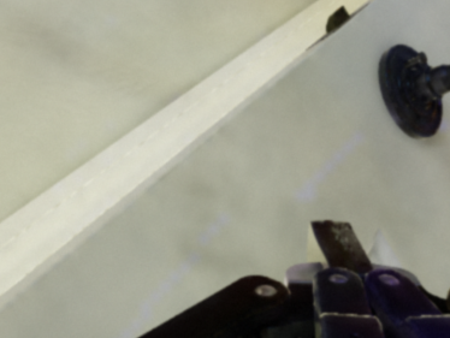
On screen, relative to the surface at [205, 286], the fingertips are higher.
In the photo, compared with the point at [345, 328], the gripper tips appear higher.
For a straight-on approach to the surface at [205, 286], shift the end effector 4.2 centimetres left and 2.8 centimetres down.
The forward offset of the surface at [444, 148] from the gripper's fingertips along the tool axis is 18.8 centimetres.
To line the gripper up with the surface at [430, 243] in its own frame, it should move 9.1 centimetres right and 5.9 centimetres down.
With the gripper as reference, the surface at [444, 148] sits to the right.
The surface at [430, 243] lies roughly 17.1 centimetres from the fingertips.
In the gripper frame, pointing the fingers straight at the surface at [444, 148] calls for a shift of 11.7 centimetres right and 1.3 centimetres down.
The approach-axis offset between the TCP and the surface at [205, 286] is 2.4 centimetres.
